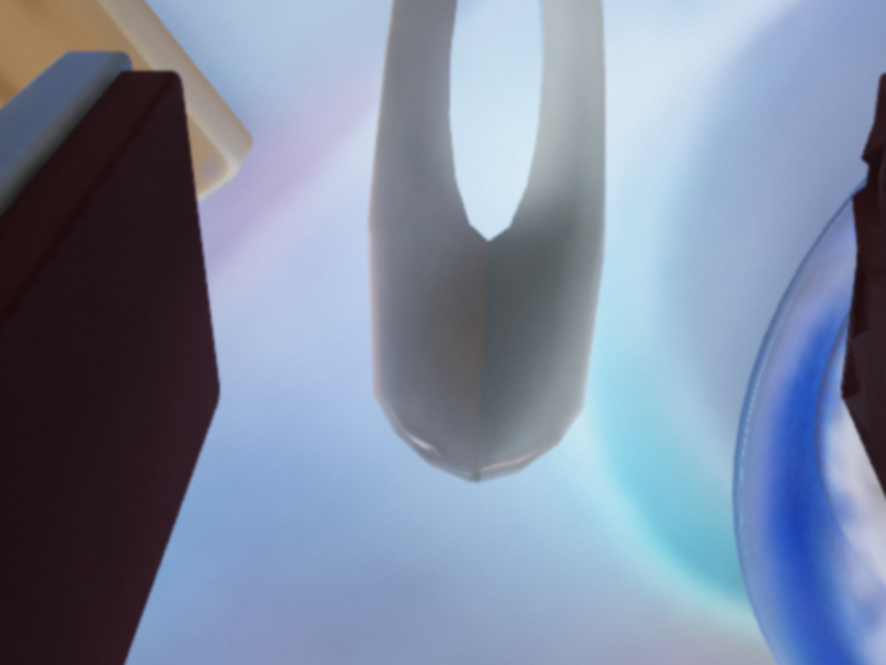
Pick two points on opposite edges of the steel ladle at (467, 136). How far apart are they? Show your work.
True size ≈ 1.6 cm
Edges: (375, 136), (605, 136)
Size in pixels = 605 − 375 = 230 px
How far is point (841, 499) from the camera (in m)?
0.266
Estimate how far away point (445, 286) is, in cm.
8.3
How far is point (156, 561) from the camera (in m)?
0.066
